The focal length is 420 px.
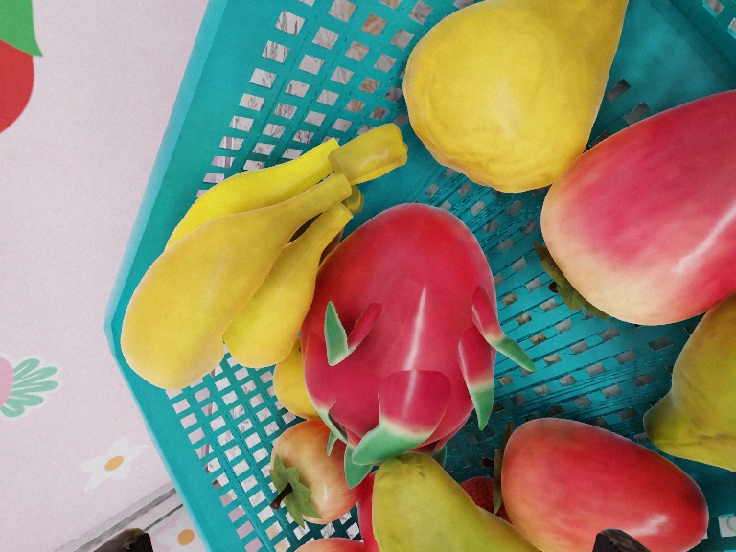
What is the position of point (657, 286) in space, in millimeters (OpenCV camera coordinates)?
(82, 3, 118)

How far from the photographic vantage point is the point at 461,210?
0.663 feet

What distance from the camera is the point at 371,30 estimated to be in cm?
21.2

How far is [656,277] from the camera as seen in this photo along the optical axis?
0.383ft

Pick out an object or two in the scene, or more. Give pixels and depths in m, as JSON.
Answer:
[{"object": "red fake dragon fruit", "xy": [402, 287], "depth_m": 0.149}, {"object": "yellow fake fruit", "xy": [504, 62], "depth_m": 0.116}, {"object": "teal plastic basket", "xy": [245, 29], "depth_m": 0.128}]

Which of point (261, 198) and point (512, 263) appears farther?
point (512, 263)

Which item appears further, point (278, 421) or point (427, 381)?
point (278, 421)

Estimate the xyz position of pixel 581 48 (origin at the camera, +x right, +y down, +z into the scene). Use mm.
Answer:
(64, -68, 125)

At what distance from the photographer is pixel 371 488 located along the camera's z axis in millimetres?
240

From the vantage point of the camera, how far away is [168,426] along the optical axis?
0.850ft

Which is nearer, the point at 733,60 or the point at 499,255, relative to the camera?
the point at 733,60

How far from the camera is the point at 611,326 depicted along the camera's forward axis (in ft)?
0.565

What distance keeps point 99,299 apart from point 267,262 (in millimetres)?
266

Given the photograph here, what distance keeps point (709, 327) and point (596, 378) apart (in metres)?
0.068

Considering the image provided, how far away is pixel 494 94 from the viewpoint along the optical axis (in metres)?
0.118

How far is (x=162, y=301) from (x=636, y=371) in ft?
0.598

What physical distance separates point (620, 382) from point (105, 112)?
335mm

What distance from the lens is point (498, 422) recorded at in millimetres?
218
